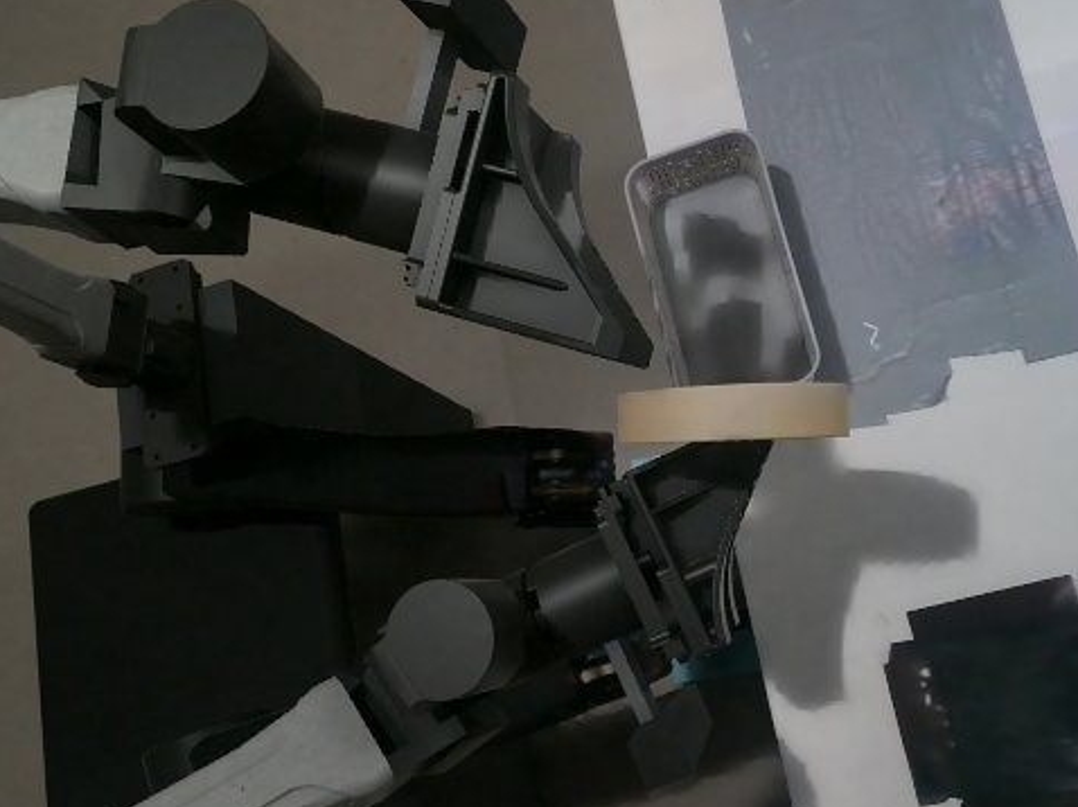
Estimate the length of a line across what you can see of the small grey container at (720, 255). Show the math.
Real size ≈ 9.6 cm
Opposite edges: (649, 285), (791, 250)
Size in the image = √((791 - 649)² + (285 - 250)²) = 146 px
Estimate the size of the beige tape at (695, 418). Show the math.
Real size ≈ 10.4 cm
Opposite edges: (618, 416), (847, 408)
Size in the image = √((847 - 618)² + (416 - 408)²) = 229 px
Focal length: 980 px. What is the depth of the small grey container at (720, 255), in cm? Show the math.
Depth = focal length × real size / size in the image = 980 × 9.6 / 146 = 64.4 cm
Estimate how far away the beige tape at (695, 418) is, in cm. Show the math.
Depth = focal length × real size / size in the image = 980 × 10.4 / 229 = 44.5 cm
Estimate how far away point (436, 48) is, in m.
0.447
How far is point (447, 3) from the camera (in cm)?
40.8
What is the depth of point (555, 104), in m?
1.615
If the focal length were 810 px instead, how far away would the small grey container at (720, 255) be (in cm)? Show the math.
Depth = focal length × real size / size in the image = 810 × 9.6 / 146 = 53.3 cm
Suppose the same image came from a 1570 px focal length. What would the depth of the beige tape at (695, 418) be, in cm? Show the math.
Depth = focal length × real size / size in the image = 1570 × 10.4 / 229 = 71.3 cm
